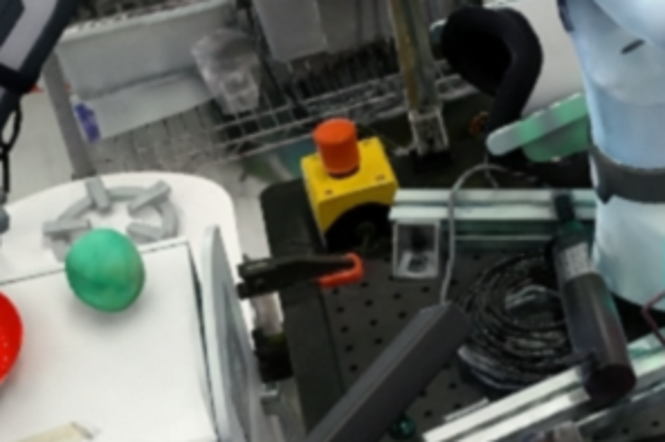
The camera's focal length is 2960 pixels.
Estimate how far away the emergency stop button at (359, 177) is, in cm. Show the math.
Physical size ≈ 7.6 cm
Edge pixels: (308, 194), (390, 168)
Size in the image = sqrt((390 - 308)^2 + (194 - 168)^2) = 86 px
Distance = focal length * physical size / size in the image = 2960 * 7.6 / 86 = 261.6 cm
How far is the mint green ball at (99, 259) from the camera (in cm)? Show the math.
Physical size ≈ 6.9 cm
Edge pixels: (86, 233), (124, 309)
Size in the image = sqrt((124 - 86)^2 + (309 - 233)^2) = 85 px
Distance = focal length * physical size / size in the image = 2960 * 6.9 / 85 = 240.3 cm
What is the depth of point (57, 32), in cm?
205.9
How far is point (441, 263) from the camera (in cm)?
259.7
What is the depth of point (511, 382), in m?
2.488
